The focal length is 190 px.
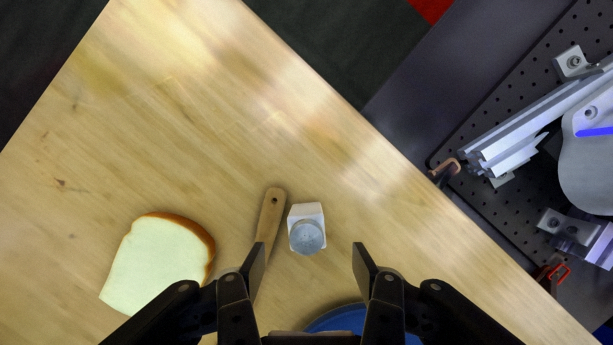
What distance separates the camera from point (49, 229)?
9.22 inches

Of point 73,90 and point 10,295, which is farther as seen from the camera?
point 10,295

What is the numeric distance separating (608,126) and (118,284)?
1.941 feet

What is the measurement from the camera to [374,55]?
98.6 cm

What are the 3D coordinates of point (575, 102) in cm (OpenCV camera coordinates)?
(34.8, -9.0, 24.5)

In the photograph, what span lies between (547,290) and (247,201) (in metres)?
0.491

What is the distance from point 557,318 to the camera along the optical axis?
248mm

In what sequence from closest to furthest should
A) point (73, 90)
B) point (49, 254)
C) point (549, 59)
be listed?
point (73, 90) < point (49, 254) < point (549, 59)

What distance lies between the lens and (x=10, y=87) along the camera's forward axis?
1.004m

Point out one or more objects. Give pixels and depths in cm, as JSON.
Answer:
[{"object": "white salt shaker", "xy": [312, 212], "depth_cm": 18.4}, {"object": "wooden spatula", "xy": [265, 231], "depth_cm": 22.5}]

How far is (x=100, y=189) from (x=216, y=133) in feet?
0.517

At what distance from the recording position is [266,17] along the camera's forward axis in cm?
96.6

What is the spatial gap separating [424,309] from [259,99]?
223 millimetres

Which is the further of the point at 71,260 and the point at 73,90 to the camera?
the point at 71,260

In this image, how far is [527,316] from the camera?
0.811 feet

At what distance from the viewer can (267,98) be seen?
217 millimetres

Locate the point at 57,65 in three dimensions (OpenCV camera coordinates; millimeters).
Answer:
(-1304, -560, 992)

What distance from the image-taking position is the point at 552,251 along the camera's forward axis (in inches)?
12.52
